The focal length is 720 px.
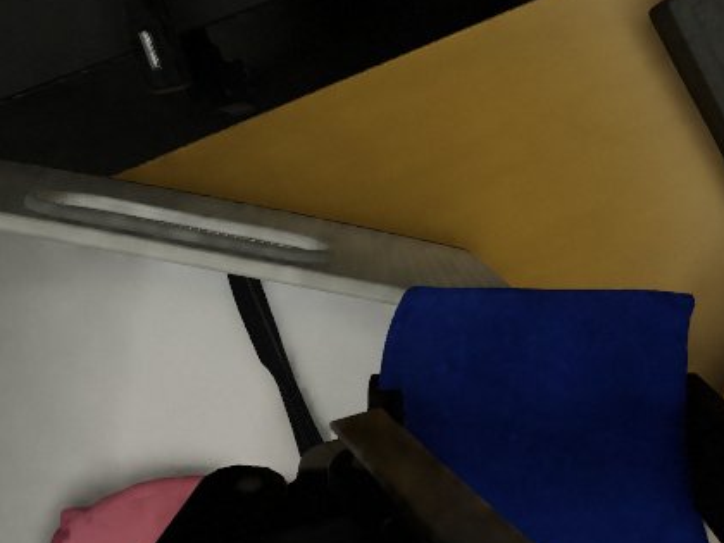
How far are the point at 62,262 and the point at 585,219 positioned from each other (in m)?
0.269

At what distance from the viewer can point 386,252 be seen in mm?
303

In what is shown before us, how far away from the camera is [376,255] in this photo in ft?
0.939

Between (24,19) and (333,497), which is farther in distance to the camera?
(24,19)

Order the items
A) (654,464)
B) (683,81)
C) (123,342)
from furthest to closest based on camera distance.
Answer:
(123,342) > (683,81) > (654,464)

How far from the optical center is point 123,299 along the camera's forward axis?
0.379 metres

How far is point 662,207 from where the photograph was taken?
370 mm

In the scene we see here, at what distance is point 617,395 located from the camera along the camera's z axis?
14.9cm

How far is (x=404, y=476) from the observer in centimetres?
10.0

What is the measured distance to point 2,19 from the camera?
1.223ft

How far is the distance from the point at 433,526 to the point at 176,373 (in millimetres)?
319

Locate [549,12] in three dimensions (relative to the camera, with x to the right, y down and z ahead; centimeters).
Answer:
(9.0, -12.5, 34.8)

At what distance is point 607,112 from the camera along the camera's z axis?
0.359 meters

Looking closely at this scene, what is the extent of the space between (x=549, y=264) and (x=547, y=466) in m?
0.238

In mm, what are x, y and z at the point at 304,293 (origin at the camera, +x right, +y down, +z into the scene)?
(-30, 12, 378)

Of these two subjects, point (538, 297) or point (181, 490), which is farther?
point (181, 490)
